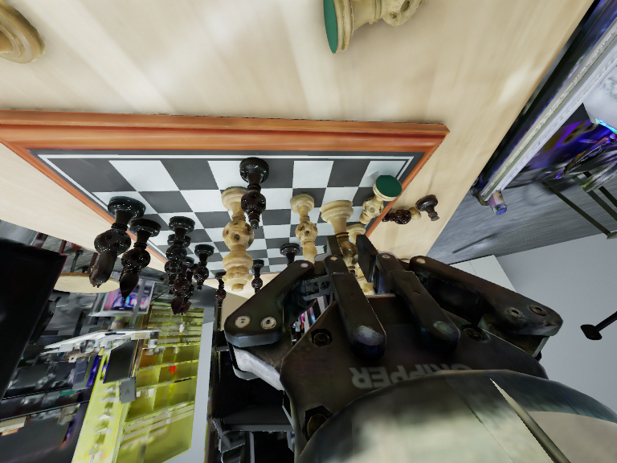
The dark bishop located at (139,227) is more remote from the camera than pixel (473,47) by 0.091m.
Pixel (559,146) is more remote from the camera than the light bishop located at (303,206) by 0.188m.
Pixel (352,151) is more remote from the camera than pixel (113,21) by 0.079m.
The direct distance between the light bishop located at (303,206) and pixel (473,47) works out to 0.192m.
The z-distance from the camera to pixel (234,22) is 0.126m.
